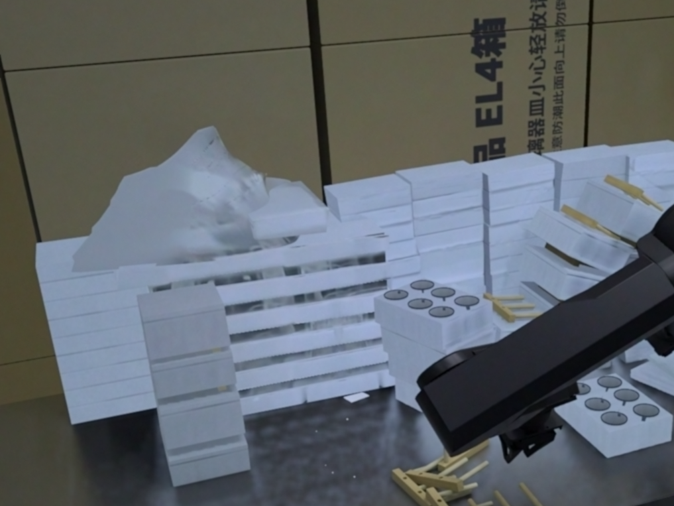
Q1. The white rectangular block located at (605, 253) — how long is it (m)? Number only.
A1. 0.24

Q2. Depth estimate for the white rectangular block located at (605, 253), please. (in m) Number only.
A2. 1.97

